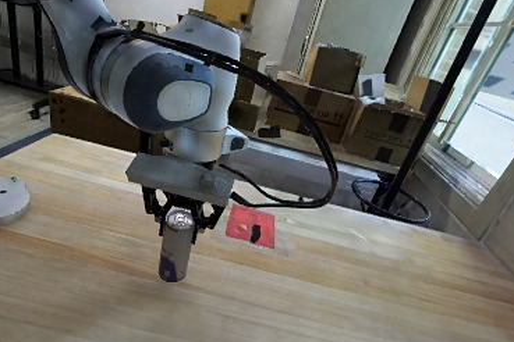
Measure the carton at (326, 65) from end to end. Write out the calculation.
Real size ~ 28.5 cm
Edges: (308, 61), (359, 74)
Apparent size = sqrt((359 - 308)**2 + (74 - 61)**2) = 53 px
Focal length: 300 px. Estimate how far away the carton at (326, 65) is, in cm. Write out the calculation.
Depth = focal length * real size / apparent size = 300 * 28.5 / 53 = 161.3 cm
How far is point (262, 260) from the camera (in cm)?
70.5
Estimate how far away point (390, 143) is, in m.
1.512
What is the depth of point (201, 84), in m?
0.331
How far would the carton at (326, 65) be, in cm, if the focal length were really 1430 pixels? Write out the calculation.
Depth = focal length * real size / apparent size = 1430 * 28.5 / 53 = 769.0 cm
